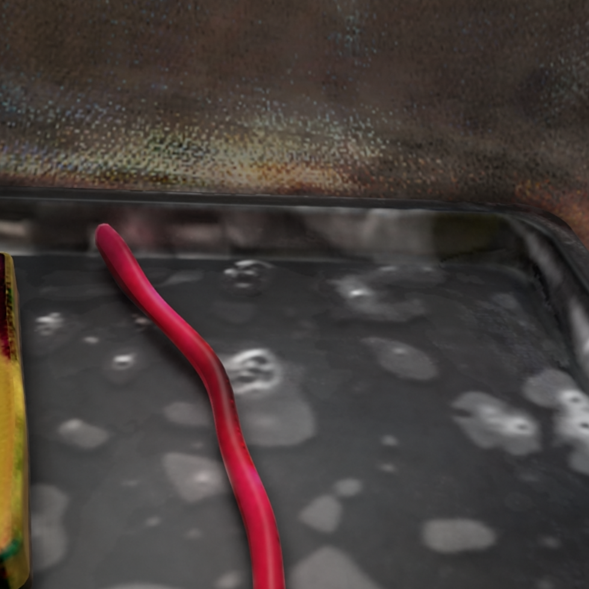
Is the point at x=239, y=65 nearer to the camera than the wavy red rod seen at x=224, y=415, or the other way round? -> the wavy red rod seen at x=224, y=415
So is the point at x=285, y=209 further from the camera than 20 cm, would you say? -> yes
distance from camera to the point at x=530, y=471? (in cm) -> 18.3 cm
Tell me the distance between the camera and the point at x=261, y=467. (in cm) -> 17.8 cm
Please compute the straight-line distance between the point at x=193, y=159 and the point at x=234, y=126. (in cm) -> 2.2 cm
